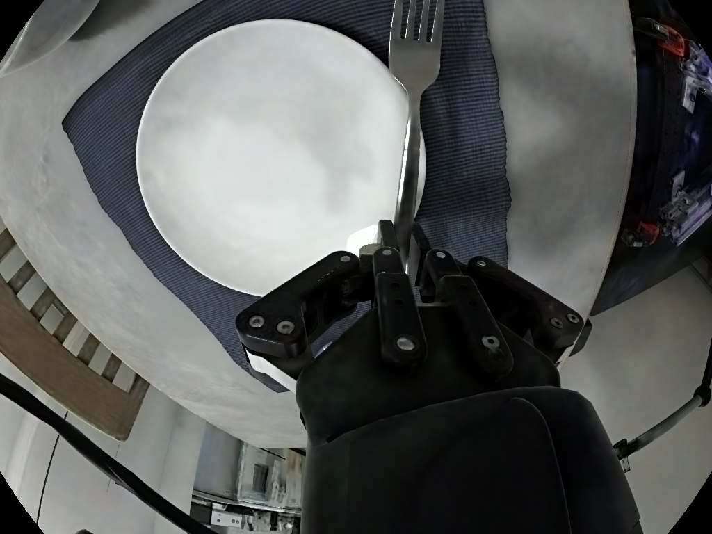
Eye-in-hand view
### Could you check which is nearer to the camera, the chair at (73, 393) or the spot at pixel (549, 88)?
Measured from the camera, the closer of the chair at (73, 393) and the spot at pixel (549, 88) is the spot at pixel (549, 88).

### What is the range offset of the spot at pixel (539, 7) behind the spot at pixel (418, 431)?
Taking the spot at pixel (418, 431) as the reference, the spot at pixel (539, 7) is farther away by 68 millimetres.

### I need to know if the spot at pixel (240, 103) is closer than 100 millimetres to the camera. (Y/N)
N.

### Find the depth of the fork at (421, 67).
The range from the camera to the fork at (421, 67) is 109 millimetres.

